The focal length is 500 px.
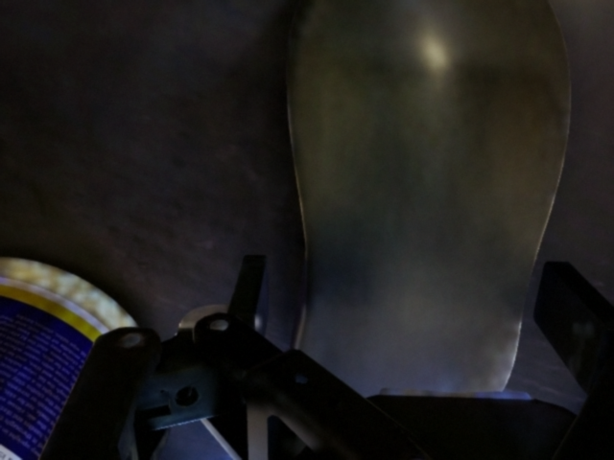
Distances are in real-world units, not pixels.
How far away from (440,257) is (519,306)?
3.4cm

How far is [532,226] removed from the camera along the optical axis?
0.444ft

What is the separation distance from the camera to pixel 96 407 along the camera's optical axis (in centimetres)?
9.1

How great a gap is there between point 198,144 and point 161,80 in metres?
0.023

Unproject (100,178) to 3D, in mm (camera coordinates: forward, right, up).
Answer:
(175, -72, 18)

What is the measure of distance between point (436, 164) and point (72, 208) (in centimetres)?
12.9

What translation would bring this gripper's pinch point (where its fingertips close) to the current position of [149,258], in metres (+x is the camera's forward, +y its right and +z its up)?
(0.015, -0.089, 0.002)

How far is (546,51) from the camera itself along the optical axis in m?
0.123

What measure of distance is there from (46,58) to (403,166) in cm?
11.9

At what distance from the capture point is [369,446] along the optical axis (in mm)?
78

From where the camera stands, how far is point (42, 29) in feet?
0.511

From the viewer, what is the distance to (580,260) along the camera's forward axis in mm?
185

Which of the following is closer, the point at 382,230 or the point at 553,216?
the point at 382,230

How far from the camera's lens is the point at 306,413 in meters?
0.084

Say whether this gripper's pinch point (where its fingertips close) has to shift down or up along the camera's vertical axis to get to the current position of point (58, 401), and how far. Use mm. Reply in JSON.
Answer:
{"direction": "down", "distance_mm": 37}

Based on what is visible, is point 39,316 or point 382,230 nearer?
point 382,230

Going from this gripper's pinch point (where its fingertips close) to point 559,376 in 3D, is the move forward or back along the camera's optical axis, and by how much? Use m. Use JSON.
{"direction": "forward", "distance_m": 0.033}

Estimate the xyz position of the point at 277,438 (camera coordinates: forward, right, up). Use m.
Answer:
(0.098, -0.006, -0.041)

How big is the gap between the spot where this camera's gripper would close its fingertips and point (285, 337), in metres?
0.057

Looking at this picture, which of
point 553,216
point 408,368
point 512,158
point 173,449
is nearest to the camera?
point 512,158

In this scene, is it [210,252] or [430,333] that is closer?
[430,333]

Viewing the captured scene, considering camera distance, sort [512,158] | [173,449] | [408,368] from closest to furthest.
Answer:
[512,158], [408,368], [173,449]

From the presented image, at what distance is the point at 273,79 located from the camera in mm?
161

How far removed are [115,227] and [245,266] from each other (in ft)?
0.207

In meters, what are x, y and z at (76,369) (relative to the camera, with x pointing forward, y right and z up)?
(0.157, -0.072, -0.043)

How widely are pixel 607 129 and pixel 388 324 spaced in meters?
0.099

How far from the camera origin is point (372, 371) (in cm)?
15.0
